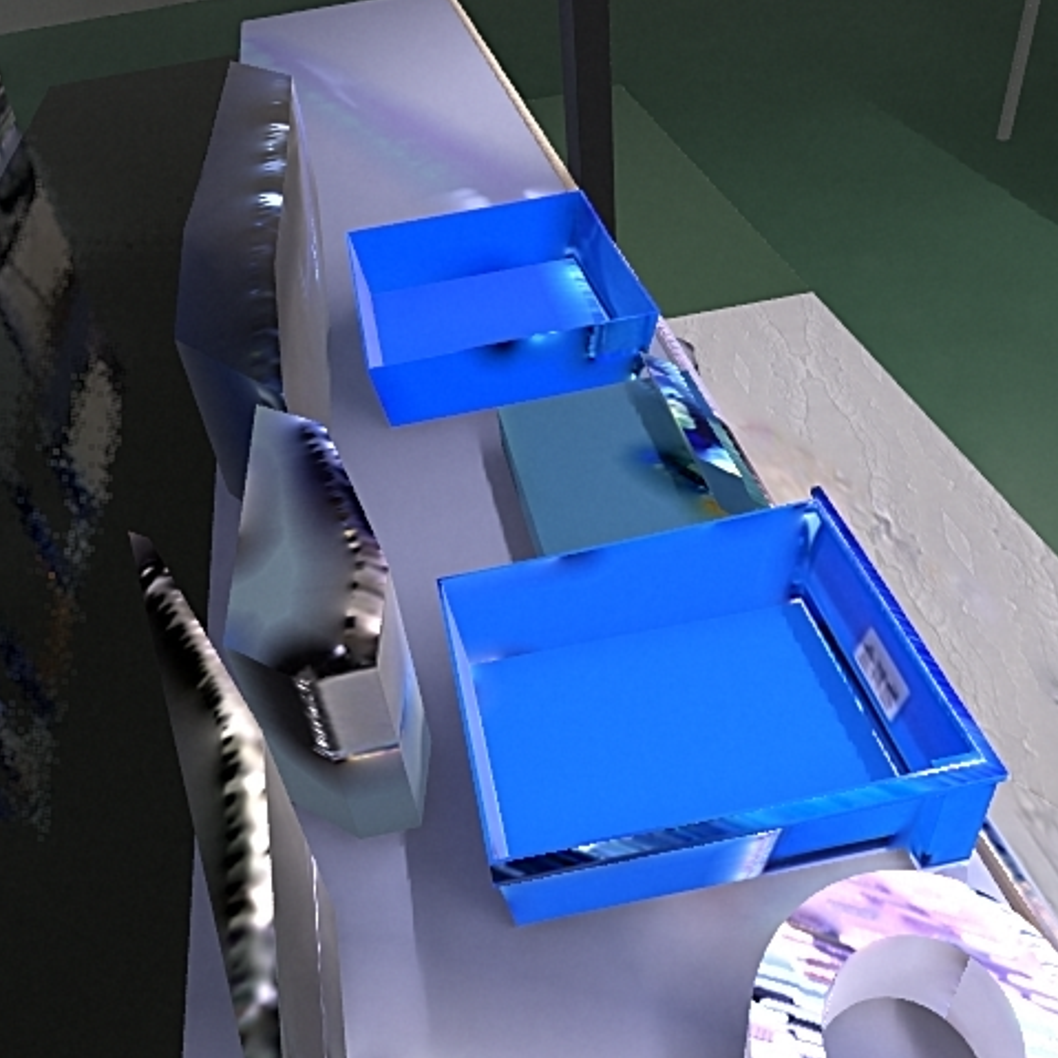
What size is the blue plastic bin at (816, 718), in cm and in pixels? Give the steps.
Real size: about 25.5 cm
Edges: (468, 755), (940, 667)
Size in the image = sqrt((940 - 468)^2 + (755 - 667)^2) = 480 px
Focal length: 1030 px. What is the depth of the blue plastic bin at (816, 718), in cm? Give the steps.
Distance = focal length * real size / size in the image = 1030 * 25.5 / 480 = 54.7 cm
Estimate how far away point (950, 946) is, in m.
0.439
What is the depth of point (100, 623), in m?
1.369
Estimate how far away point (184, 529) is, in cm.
150.5
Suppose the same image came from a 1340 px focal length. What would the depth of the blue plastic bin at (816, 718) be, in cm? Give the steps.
Distance = focal length * real size / size in the image = 1340 * 25.5 / 480 = 71.2 cm
